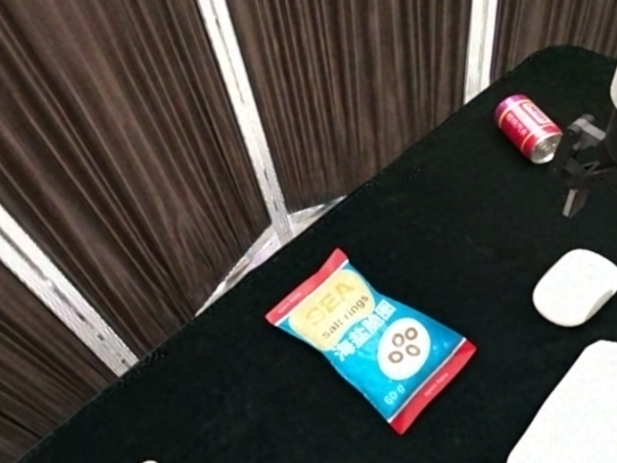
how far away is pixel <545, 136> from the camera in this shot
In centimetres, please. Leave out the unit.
68.9
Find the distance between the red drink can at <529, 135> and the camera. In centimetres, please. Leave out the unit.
70.2
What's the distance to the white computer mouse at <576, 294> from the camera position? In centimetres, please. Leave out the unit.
57.5
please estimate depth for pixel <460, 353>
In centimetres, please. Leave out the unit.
58.0
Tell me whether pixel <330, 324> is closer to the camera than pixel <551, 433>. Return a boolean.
False
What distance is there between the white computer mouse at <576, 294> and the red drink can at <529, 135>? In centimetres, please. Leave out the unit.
22.7
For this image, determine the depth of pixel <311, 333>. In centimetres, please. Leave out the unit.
60.2
